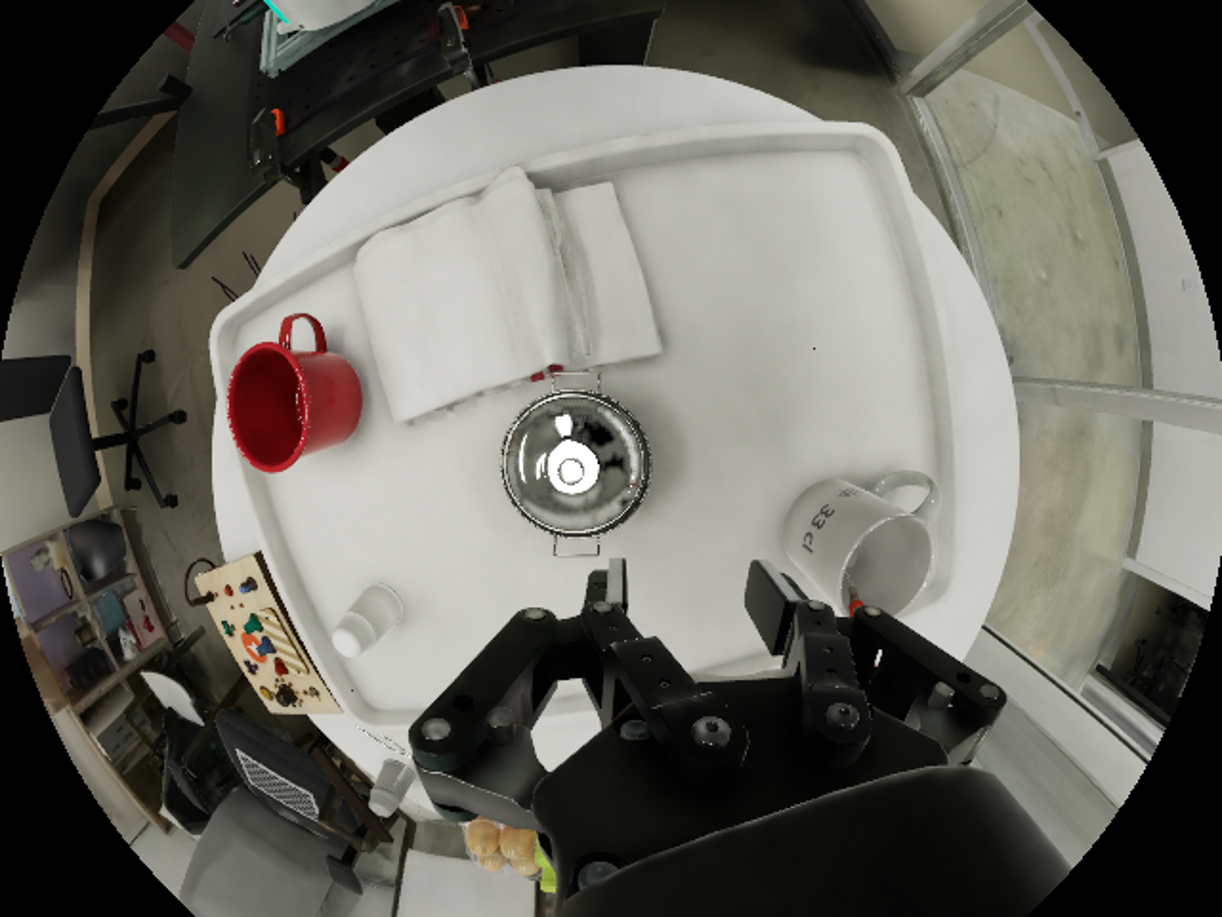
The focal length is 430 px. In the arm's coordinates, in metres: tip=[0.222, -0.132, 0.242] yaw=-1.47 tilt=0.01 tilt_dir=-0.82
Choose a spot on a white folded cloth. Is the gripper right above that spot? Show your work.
White folded cloth: pixel (510, 251)
Spot straight below the gripper: (651, 486)
Error right in the image ≈ -0.102 m
Error up in the image ≈ 0.160 m
Image right, in the arm's axes = (cos(yaw), sin(yaw)) = (cos(-1.47), sin(-1.47)) = (0.101, -0.995)
Image up, in the arm's axes = (-sin(yaw), cos(yaw)) = (0.995, 0.101)
Move = error right * image right + error up * image up = -0.102 * (0.101, -0.995) + 0.160 * (0.995, 0.101) = (0.149, 0.118) m
New position = tip + move = (0.222, -0.132) + (0.149, 0.118) = (0.371, -0.014) m
Length of the move = sqrt(0.149^2 + 0.118^2) = 0.190 m
Lined up (within 0.02 m)? 0.190 >= 0.02, so no
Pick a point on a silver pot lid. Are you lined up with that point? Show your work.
Silver pot lid: pixel (571, 472)
Spot straight below the gripper: (651, 486)
Error right in the image ≈ -0.054 m
Error up in the image ≈ 0.020 m
Image right, in the arm's axes = (cos(yaw), sin(yaw)) = (cos(-1.47), sin(-1.47)) = (0.101, -0.995)
Image up, in the arm's axes = (-sin(yaw), cos(yaw)) = (0.995, 0.101)
Move = error right * image right + error up * image up = -0.054 * (0.101, -0.995) + 0.020 * (0.995, 0.101) = (0.014, 0.056) m
New position = tip + move = (0.222, -0.132) + (0.014, 0.056) = (0.236, -0.076) m
Length of the move = sqrt(0.014^2 + 0.056^2) = 0.058 m
Lined up (within 0.02 m)? 0.058 >= 0.02, so no
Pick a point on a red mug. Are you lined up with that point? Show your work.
Red mug: pixel (319, 396)
Spot straight below the gripper: (651, 486)
Error right in the image ≈ -0.231 m
Error up in the image ≈ 0.065 m
Image right, in the arm's axes = (cos(yaw), sin(yaw)) = (cos(-1.47), sin(-1.47)) = (0.101, -0.995)
Image up, in the arm's axes = (-sin(yaw), cos(yaw)) = (0.995, 0.101)
Move = error right * image right + error up * image up = -0.231 * (0.101, -0.995) + 0.065 * (0.995, 0.101) = (0.041, 0.236) m
New position = tip + move = (0.222, -0.132) + (0.041, 0.236) = (0.263, 0.104) m
Length of the move = sqrt(0.041^2 + 0.236^2) = 0.240 m
Lined up (within 0.02 m)? 0.240 >= 0.02, so no
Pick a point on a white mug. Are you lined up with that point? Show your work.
White mug: pixel (898, 532)
Spot straight below the gripper: (651, 486)
Error right in the image ≈ 0.184 m
Error up in the image ≈ -0.016 m
Image right, in the arm's axes = (cos(yaw), sin(yaw)) = (cos(-1.47), sin(-1.47)) = (0.101, -0.995)
Image up, in the arm's axes = (-sin(yaw), cos(yaw)) = (0.995, 0.101)
Move = error right * image right + error up * image up = 0.184 * (0.101, -0.995) + (-0.016) * (0.995, 0.101) = (0.003, -0.185) m
New position = tip + move = (0.222, -0.132) + (0.003, -0.185) = (0.225, -0.317) m
Length of the move = sqrt(0.003^2 + (-0.185)^2) = 0.185 m
Lined up (within 0.02 m)? 0.185 >= 0.02, so no
